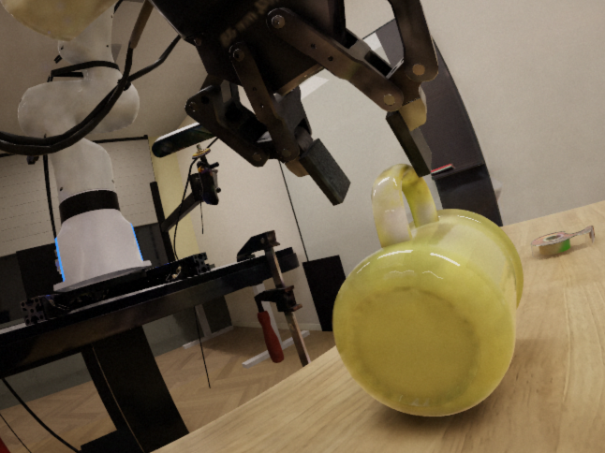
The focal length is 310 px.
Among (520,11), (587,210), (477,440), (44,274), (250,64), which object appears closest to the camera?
(477,440)

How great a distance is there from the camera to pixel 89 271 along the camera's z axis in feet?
1.257

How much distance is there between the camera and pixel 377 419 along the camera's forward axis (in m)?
0.133

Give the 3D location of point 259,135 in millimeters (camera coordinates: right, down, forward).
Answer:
(-26, -57, 185)

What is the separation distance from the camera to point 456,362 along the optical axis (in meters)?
0.105

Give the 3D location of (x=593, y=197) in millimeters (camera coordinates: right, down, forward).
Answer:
(1383, -155, 1004)

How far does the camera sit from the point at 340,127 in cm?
199.1

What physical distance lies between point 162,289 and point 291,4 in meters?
0.359

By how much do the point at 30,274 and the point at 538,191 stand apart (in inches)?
84.74

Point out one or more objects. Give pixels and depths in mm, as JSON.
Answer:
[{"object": "tape dispenser", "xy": [551, 247], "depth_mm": 267}, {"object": "yellow-green mug", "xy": [411, 341], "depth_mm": 116}]

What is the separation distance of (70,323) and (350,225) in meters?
1.908

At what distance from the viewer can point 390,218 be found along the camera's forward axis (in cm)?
12.8

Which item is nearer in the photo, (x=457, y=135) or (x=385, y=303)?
(x=385, y=303)

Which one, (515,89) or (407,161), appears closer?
(515,89)

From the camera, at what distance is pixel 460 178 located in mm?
1496

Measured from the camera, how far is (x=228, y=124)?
0.164 meters

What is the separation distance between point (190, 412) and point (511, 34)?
270.0cm

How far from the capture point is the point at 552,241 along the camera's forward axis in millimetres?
279
